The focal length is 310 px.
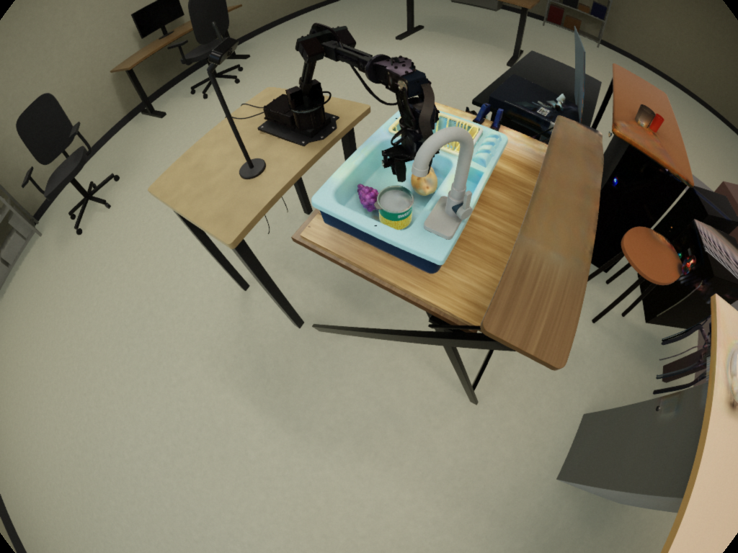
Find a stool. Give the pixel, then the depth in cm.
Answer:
[636,247], 86.5 cm

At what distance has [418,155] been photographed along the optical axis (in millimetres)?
345

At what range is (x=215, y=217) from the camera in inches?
26.94

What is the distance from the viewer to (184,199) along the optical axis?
0.732 m

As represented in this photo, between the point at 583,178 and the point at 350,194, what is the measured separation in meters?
0.487

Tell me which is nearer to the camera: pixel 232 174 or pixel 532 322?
pixel 532 322

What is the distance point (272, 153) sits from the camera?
777 millimetres

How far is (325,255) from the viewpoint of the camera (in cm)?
59.0

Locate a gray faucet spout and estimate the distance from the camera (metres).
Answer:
(438, 140), 0.329 metres

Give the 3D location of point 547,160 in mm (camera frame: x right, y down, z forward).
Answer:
(368, -239, 536)

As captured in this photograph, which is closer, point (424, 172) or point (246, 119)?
point (424, 172)

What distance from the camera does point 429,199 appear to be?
591 millimetres

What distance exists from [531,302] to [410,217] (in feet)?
0.851

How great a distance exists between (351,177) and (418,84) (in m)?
0.252

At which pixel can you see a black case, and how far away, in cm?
[532,108], 86.9 cm

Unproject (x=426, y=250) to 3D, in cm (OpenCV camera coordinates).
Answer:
(8.8, -3.9, 46.7)

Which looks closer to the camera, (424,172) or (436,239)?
(424,172)

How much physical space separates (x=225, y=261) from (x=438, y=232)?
3.323 feet

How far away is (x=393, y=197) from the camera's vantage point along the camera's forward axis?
0.536 meters

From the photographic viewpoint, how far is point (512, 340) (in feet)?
1.241
